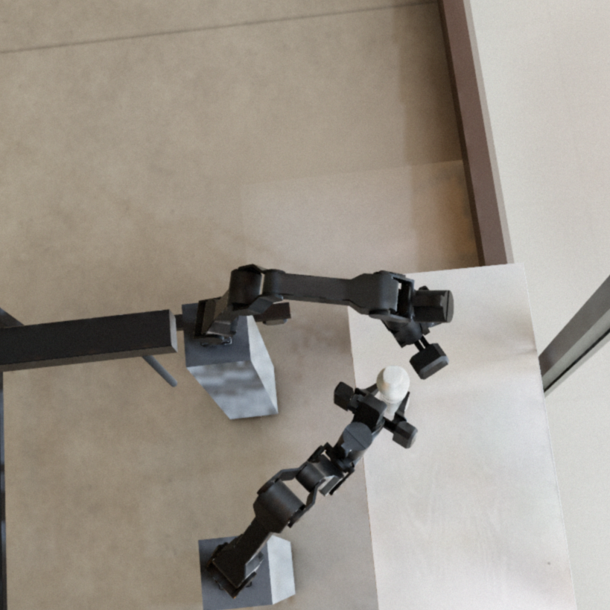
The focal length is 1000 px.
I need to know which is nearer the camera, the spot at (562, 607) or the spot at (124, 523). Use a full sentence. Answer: Looking at the spot at (562, 607) and the spot at (124, 523), what sits nearer the lens is the spot at (562, 607).
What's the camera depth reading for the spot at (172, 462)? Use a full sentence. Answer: Measured from the camera, the spot at (172, 462) is 290 cm away.
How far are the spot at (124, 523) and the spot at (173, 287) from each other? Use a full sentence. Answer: The estimated distance from the spot at (173, 287) to the spot at (124, 523) is 70 cm.
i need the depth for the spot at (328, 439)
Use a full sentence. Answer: The depth of the spot at (328, 439) is 290 cm.
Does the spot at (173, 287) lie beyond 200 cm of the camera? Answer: Yes
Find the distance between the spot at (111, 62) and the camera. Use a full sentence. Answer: Looking through the camera, the spot at (111, 62) is about 323 cm away.
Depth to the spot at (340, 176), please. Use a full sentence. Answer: From the lens, the spot at (340, 176) is about 310 cm away.
